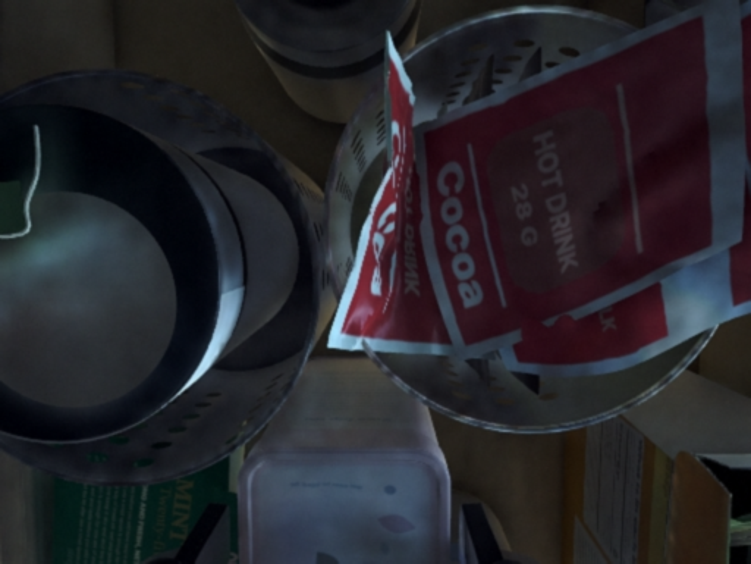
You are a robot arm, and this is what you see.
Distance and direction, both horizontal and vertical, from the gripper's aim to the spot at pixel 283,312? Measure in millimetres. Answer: 37 mm to the left and 62 mm up should do it.
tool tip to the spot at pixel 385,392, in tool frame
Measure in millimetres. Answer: 15 mm to the right, 38 mm up and 25 mm forward in the gripper frame.
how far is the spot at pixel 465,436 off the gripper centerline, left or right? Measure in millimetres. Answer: 60 mm to the right, roughly.
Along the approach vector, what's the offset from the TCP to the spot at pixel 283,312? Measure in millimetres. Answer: Roughly 90 mm ahead of the tips.
